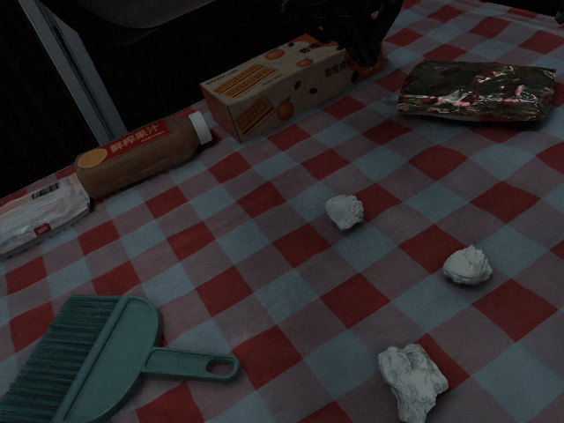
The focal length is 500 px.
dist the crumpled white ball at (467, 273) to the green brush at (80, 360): 31.0 cm.
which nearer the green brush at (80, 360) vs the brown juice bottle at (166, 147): The green brush.
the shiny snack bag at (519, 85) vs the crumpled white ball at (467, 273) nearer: The crumpled white ball.
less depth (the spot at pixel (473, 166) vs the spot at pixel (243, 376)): The spot at pixel (243, 376).
